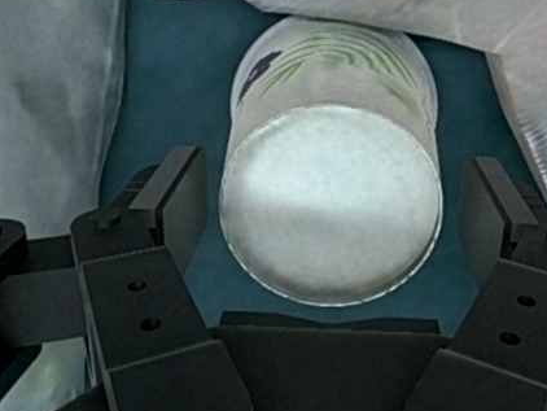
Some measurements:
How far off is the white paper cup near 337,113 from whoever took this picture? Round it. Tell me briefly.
Roughly 14 cm.
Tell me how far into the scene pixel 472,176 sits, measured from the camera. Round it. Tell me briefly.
About 14 cm from the camera.
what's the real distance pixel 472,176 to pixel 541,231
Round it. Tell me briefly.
Looks like 3 cm.
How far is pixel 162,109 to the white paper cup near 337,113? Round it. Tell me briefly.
Somewhere around 10 cm.
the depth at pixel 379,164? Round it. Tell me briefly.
Approximately 14 cm.
